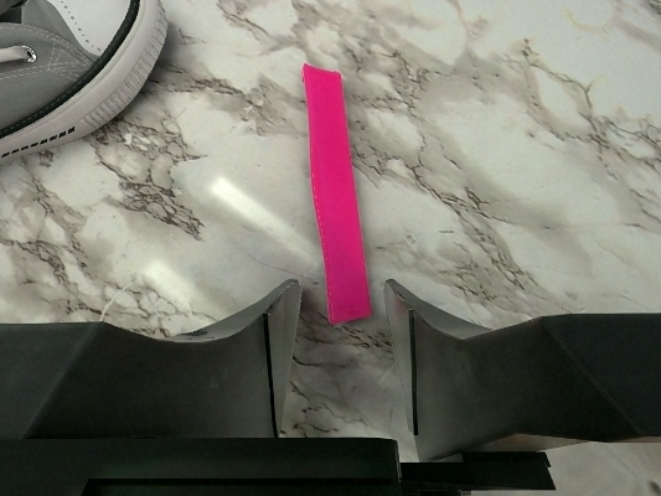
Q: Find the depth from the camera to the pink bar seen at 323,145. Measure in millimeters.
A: 158 millimeters
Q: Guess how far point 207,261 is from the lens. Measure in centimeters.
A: 17.0 centimeters
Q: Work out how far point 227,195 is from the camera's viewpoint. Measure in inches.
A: 6.9 inches
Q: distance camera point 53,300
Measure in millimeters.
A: 173 millimeters
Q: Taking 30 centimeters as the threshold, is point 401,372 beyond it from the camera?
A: no
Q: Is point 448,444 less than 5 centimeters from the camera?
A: no
